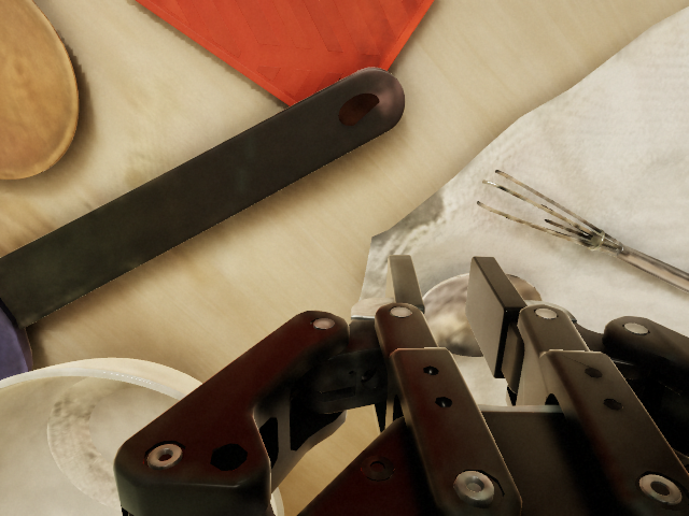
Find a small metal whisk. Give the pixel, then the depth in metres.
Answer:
(651,263), 0.217 metres

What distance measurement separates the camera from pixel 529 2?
0.629ft

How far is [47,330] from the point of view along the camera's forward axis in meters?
0.247

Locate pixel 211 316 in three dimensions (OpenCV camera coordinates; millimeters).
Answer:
(-60, 27, 243)

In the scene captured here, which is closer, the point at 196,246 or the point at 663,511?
the point at 663,511

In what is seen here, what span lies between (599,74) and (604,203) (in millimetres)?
51

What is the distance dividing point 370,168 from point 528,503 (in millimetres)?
156

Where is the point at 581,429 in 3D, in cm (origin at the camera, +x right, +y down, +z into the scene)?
(3.8, 2.8, 8.6)

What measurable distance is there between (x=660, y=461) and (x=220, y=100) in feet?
0.601

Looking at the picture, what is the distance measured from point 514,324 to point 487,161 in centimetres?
8.5

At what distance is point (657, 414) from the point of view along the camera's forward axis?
0.127m

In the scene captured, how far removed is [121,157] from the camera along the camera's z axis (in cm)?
21.5

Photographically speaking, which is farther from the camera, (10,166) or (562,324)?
(10,166)

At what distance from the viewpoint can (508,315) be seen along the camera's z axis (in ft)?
0.442

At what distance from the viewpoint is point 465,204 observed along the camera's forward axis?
0.652ft

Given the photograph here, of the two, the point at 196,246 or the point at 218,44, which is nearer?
the point at 218,44

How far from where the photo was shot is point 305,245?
9.00 inches

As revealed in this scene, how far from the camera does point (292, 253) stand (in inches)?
9.06
